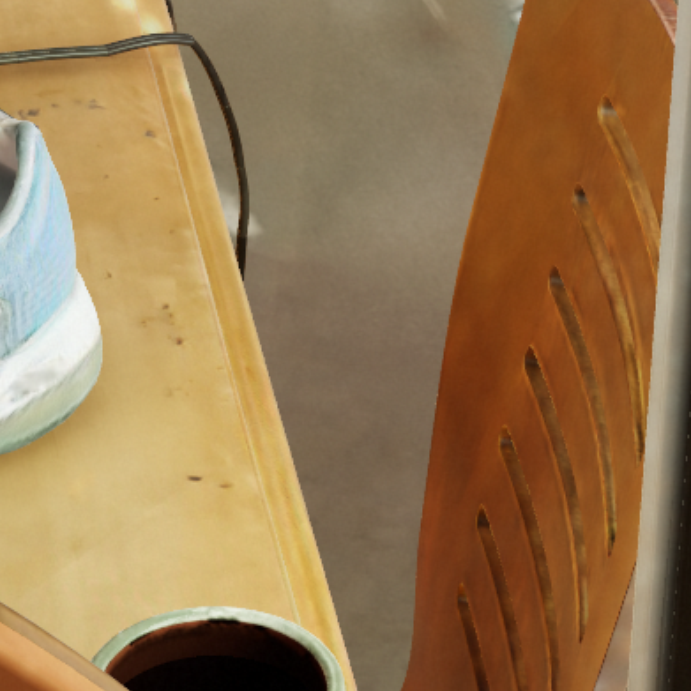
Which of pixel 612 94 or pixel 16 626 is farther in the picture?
pixel 612 94

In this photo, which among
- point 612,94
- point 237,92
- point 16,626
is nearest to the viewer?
point 16,626

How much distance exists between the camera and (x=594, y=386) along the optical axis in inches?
66.26

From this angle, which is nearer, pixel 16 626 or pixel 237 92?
pixel 16 626

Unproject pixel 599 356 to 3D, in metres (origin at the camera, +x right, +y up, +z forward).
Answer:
(0.098, -0.004, 1.664)

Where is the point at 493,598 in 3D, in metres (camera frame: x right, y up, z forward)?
(0.060, -0.102, 1.760)

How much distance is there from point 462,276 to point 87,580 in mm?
443

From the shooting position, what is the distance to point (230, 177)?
10.006 ft

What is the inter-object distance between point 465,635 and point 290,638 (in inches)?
20.96

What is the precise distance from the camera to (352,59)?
10.480 ft

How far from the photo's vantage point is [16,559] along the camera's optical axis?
4.728 ft

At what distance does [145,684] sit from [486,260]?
1.852 feet

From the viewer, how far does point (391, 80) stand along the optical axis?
317.0 centimetres

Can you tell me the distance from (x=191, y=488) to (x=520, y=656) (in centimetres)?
28.1

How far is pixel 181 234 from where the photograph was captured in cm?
161.3

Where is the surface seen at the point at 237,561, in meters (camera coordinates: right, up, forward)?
(-0.036, -0.072, 1.443)

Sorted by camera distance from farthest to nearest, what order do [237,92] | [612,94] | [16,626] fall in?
[237,92] > [612,94] > [16,626]

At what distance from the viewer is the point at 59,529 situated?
1.456m

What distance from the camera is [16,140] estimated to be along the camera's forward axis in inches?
57.81

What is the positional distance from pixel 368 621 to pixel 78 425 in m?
1.130

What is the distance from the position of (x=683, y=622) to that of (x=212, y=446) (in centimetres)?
61.3

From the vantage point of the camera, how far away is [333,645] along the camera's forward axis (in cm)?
141.5
